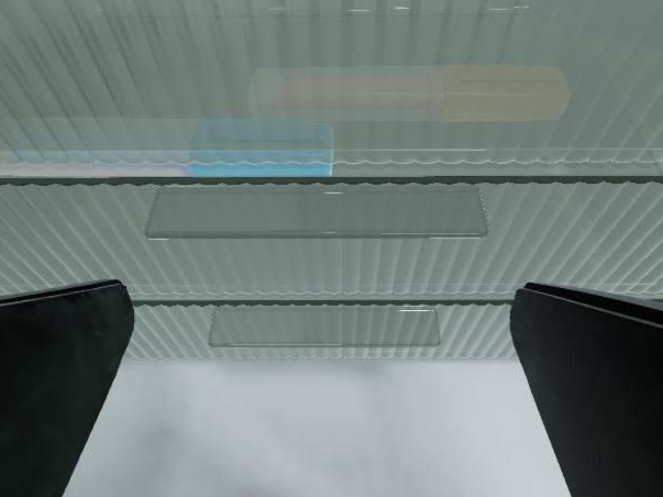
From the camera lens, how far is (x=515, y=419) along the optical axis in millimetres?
166

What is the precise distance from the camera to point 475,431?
0.539 ft

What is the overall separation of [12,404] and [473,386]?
0.149 meters

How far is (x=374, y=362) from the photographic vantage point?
18.0 cm

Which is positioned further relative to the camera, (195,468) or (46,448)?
(195,468)

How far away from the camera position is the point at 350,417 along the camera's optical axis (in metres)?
0.168

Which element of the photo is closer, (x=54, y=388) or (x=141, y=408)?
(x=54, y=388)

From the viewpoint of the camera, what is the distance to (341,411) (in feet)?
0.556

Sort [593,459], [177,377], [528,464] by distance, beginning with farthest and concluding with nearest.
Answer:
[177,377]
[528,464]
[593,459]

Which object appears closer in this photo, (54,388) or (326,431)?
(54,388)

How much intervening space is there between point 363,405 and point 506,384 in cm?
5.6

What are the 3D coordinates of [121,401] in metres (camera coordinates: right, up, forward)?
(-0.079, -0.058, 0.173)

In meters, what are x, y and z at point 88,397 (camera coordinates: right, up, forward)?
(-0.048, -0.030, 0.091)

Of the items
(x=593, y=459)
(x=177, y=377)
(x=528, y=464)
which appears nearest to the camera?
(x=593, y=459)

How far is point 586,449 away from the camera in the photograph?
0.253ft

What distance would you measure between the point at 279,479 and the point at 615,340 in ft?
0.412

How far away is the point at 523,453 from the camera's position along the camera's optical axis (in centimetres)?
16.0

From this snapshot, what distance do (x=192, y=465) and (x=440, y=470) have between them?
86 millimetres

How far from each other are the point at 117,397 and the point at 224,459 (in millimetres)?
49

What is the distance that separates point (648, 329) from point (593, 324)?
0.013 metres

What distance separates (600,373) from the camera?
7.2 centimetres

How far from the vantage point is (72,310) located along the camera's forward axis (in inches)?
3.30

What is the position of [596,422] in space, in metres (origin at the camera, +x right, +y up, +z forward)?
(0.043, -0.028, 0.074)
